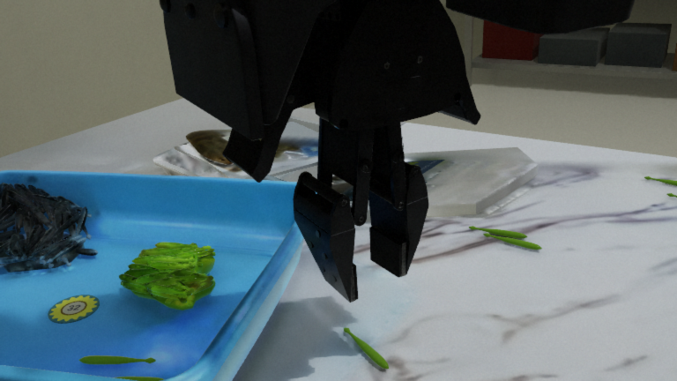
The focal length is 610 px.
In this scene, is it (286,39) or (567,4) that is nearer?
(567,4)

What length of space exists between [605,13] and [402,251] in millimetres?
176

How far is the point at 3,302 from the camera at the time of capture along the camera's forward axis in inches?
16.60

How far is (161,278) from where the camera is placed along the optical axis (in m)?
0.40

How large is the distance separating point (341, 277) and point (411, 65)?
0.11 metres

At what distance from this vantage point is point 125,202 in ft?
1.61

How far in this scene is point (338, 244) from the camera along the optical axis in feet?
0.97

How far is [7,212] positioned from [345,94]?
1.204ft

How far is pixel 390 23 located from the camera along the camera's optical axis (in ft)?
0.82

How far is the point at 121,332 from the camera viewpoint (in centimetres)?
38.2

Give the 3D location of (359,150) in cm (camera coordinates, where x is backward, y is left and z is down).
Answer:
(-28.4, -1.0, -1.9)

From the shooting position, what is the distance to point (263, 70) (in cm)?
21.2

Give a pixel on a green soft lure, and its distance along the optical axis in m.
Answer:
(359,341), 0.360 m

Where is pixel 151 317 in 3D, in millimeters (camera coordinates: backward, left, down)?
(-396, 122, 82)

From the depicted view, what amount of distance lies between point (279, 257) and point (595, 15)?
0.747 feet

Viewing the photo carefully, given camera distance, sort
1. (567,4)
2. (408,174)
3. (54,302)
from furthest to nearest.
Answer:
1. (54,302)
2. (408,174)
3. (567,4)

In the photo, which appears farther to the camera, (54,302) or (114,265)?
(114,265)

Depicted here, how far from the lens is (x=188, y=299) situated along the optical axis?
15.37 inches
